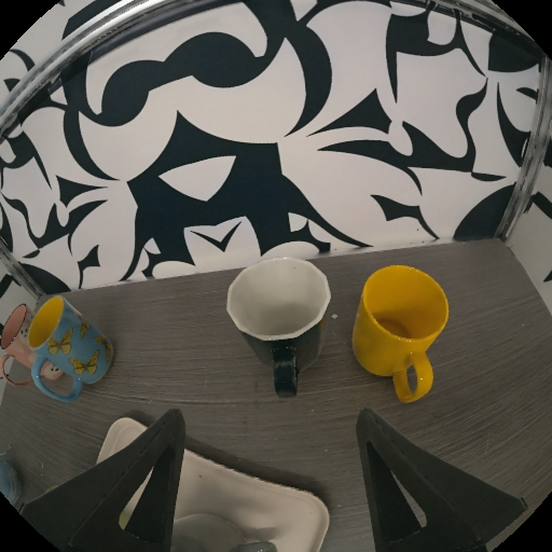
By my estimate, the blue mug at 74,342 is 22.2cm from the camera.
The surface at 151,293 is at a depth of 37.4cm.
The distance of the blue mug at 74,342 from the dark green mug at 277,331 is about 26.5cm.
In camera coordinates, the yellow mug at 401,320 has a depth of 26.0cm.
The surface at 194,335 and the yellow mug at 401,320 sit about 26.7cm from each other.
From the surface at 538,317 to the surface at 504,253 it is 14.5cm.
The scene depth at the dark green mug at 277,331 is 28.6cm.
